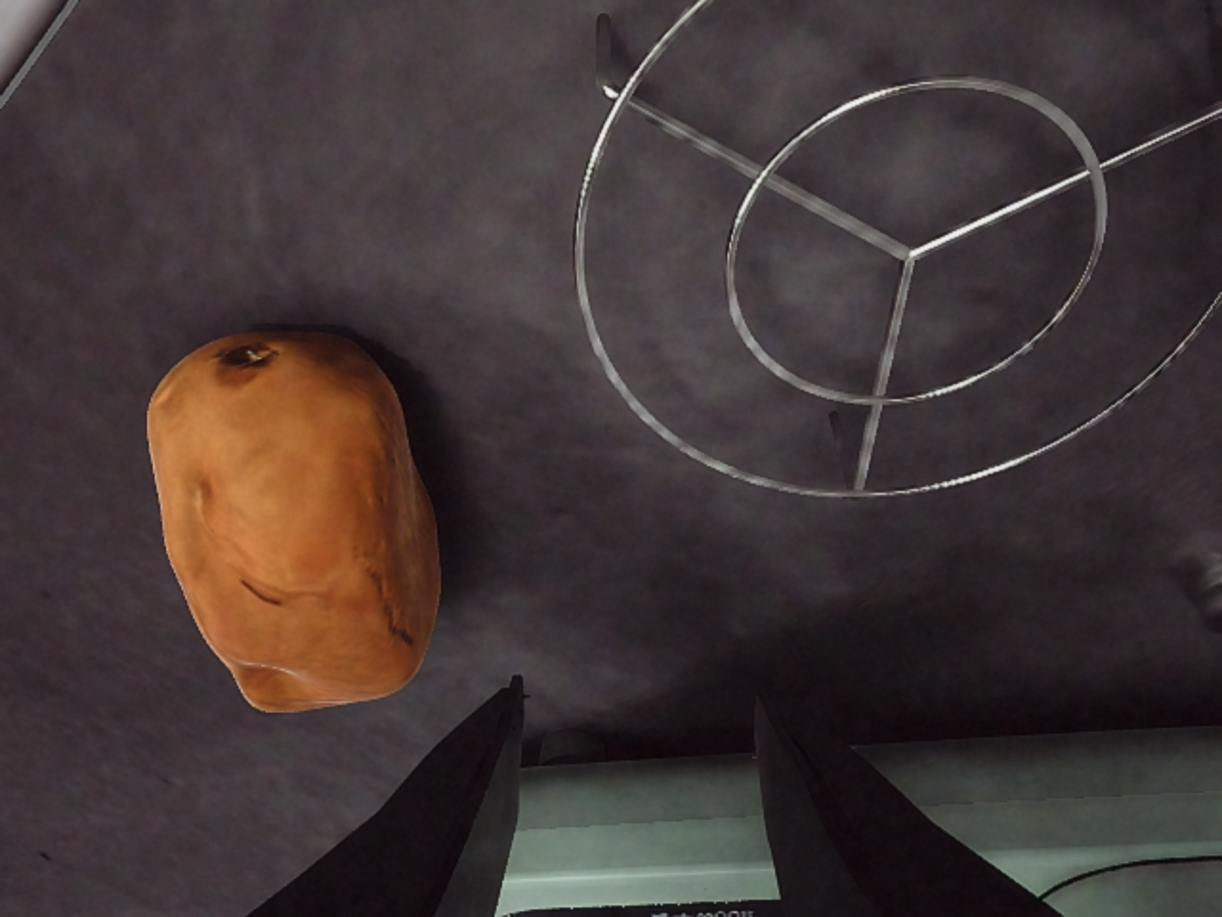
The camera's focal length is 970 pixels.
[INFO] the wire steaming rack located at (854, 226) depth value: 15.6 cm.
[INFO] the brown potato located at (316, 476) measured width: 6.1 cm.
